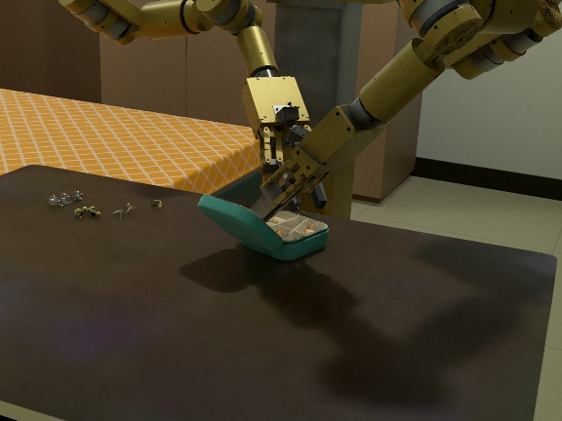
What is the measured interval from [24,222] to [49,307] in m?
0.282

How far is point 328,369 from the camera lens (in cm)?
79.8

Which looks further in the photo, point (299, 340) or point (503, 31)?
point (503, 31)

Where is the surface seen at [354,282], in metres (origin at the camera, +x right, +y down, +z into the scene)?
(0.093, 0.091, 0.999)

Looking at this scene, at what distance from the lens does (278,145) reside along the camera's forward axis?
118.1 cm

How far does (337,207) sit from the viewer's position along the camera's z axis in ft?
5.498

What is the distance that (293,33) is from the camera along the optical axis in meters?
1.559

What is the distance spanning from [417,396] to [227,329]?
22.1cm

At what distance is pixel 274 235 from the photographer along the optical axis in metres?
1.007

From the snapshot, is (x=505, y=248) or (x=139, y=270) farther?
(x=505, y=248)

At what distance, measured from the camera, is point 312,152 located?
3.150ft

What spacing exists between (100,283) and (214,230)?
0.751ft

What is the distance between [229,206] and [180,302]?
5.43 inches

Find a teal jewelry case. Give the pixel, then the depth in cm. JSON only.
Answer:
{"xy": [256, 229], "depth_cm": 97.9}

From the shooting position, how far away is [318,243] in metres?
1.087

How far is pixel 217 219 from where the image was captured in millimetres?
1030

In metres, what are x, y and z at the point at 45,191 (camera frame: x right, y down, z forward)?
(-0.382, -0.031, 1.271)

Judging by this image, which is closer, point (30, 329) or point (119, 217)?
point (30, 329)
